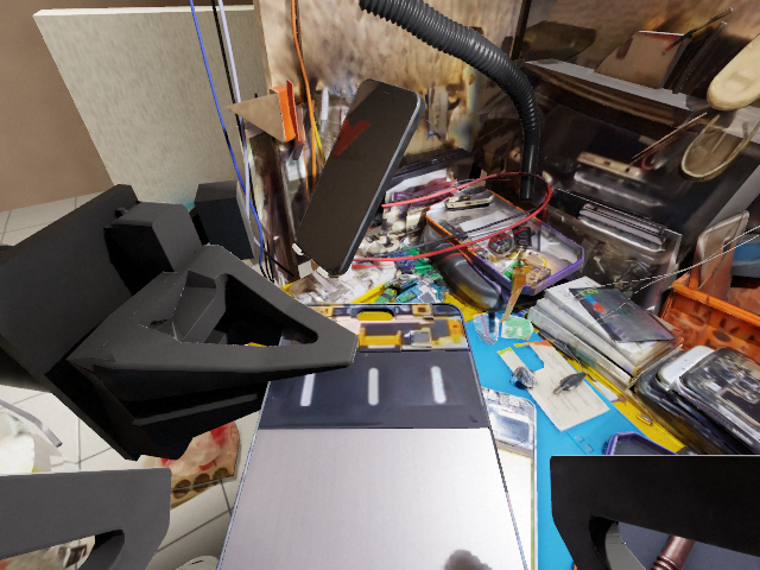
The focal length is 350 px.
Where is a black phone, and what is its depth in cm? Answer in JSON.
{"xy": [358, 191], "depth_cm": 31.3}
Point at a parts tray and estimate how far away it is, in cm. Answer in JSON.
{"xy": [553, 254], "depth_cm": 36.8}
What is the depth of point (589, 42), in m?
0.35
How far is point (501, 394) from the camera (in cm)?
29.6
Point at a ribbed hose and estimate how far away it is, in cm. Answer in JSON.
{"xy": [493, 58], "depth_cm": 28.2}
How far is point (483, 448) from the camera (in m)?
0.11
